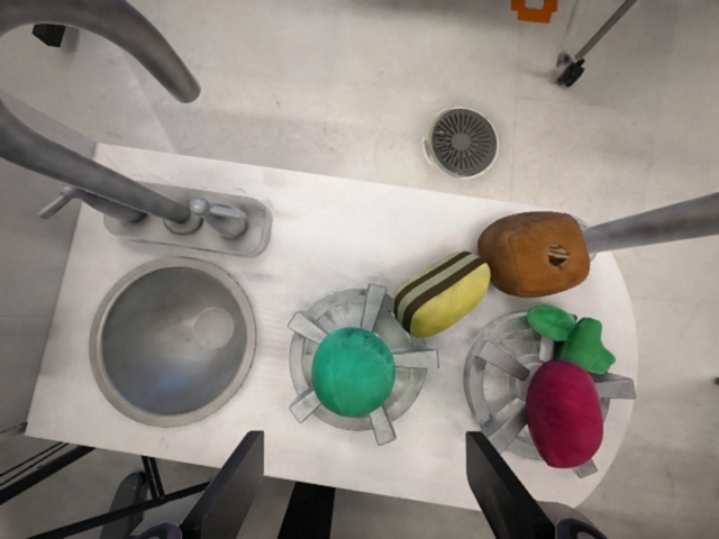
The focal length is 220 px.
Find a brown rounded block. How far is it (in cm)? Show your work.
Position in the image: (521, 267)
Opposite edges: (523, 212), (544, 296)
Apparent size = sqrt((544 - 523)^2 + (296 - 212)^2) = 87 px
Actual size: about 7.2 cm
Distance = focal length * actual size / apparent size = 220 * 7.2 / 87 = 18.2 cm
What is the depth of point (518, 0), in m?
0.75
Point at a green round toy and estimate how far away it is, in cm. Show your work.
Position in the image: (352, 361)
Opposite edges: (311, 372), (395, 372)
Apparent size = 395 - 311 = 84 px
Actual size: about 6.1 cm
Distance = focal length * actual size / apparent size = 220 * 6.1 / 84 = 16.0 cm
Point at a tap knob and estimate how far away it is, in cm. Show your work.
Position in the image: (234, 227)
Opposite edges: (189, 201), (246, 230)
Apparent size = sqrt((246 - 189)^2 + (230 - 201)^2) = 64 px
Actual size: about 5.3 cm
Distance = focal length * actual size / apparent size = 220 * 5.3 / 64 = 18.2 cm
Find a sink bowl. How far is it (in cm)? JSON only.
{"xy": [160, 374], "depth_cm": 24.9}
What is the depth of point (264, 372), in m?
0.22
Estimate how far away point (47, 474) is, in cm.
41.5
